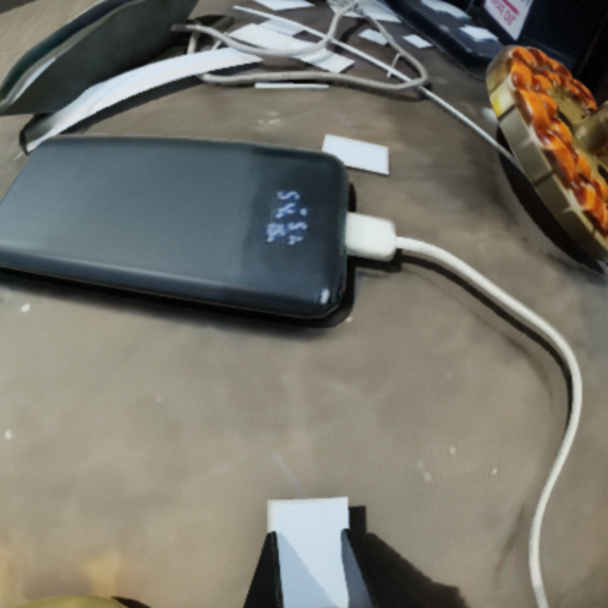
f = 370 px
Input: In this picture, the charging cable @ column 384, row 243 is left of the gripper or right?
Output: That's right.
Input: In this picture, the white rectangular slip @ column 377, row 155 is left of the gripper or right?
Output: That's right.
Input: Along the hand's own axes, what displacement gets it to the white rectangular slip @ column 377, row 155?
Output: In the end effector's frame, the offset from the fingertips to the white rectangular slip @ column 377, row 155 is 1.7 inches right, 3.9 inches up and 3.9 inches forward.
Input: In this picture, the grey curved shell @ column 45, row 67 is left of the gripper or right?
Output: That's left.
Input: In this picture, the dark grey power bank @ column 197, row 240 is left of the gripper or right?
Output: That's left.
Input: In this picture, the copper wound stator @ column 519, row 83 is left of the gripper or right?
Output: That's right.
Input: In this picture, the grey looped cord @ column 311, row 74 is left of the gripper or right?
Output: That's right.
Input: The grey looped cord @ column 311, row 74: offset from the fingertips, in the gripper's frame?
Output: You'd move 0.7 inches right, 5.9 inches up and 5.3 inches forward.
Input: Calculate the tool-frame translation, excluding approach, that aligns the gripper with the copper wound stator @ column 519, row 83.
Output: You'd move 4.2 inches right and 5.5 inches up.
